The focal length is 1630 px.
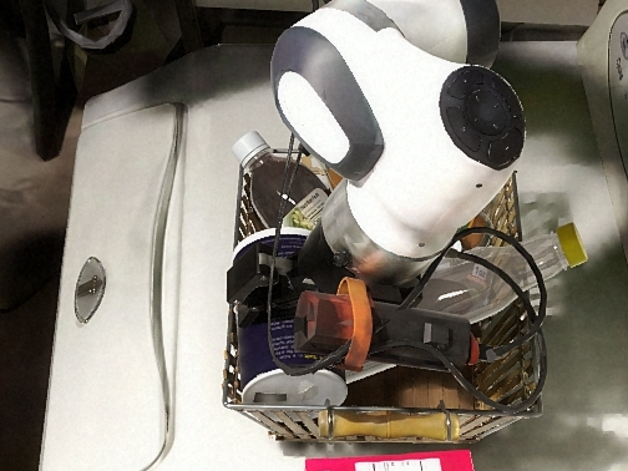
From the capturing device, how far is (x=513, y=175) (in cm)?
149.4

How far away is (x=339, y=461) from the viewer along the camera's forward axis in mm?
1157

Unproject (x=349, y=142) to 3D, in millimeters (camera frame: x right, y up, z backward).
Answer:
(23, 61, -1075)

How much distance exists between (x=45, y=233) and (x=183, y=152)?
128.1 centimetres

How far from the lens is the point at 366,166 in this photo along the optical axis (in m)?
1.09

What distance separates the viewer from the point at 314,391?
129.8 cm

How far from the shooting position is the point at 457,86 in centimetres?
104.7

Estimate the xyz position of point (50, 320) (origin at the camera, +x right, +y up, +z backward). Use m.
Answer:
(-0.447, -0.145, -2.773)

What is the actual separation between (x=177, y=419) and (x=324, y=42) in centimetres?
46.2

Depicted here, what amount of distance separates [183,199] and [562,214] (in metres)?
0.38

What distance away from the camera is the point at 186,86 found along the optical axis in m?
1.77

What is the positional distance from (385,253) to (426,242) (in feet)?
0.10

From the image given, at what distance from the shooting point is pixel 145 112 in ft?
5.83

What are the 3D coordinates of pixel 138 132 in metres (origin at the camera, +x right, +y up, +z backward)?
(-0.187, 0.109, -1.754)

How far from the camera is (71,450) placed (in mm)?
1455

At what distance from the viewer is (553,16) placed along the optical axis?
10.236 feet
